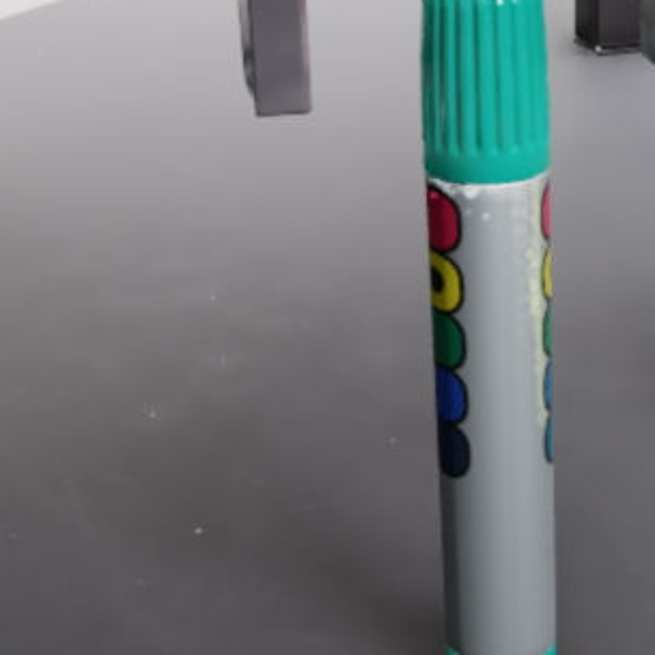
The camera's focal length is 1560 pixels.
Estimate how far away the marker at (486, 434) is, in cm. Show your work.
Physical span ≈ 1.7 cm
Endpoints: (437, 436), (553, 433)
Apparent span = sqrt((553 - 437)^2 + (436 - 433)^2) = 116 px
Distance from the camera = focal length * physical span / apparent span = 1560 * 1.7 / 116 = 22.9 cm
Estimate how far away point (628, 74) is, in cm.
67.2
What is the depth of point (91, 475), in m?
0.324
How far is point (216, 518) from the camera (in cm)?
30.4
